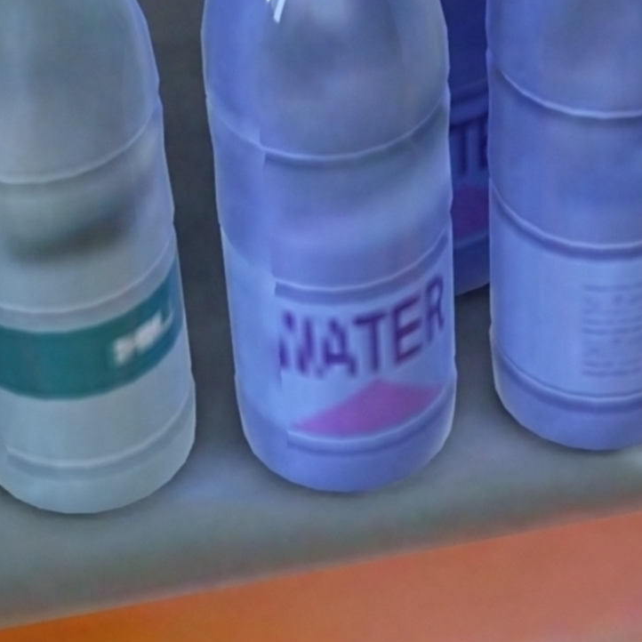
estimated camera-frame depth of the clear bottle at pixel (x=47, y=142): 68.5 cm
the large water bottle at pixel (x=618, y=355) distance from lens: 76.0 cm
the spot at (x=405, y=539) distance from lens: 77.7 cm
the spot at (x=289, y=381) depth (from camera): 75.5 cm
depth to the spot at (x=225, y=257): 74.8 cm
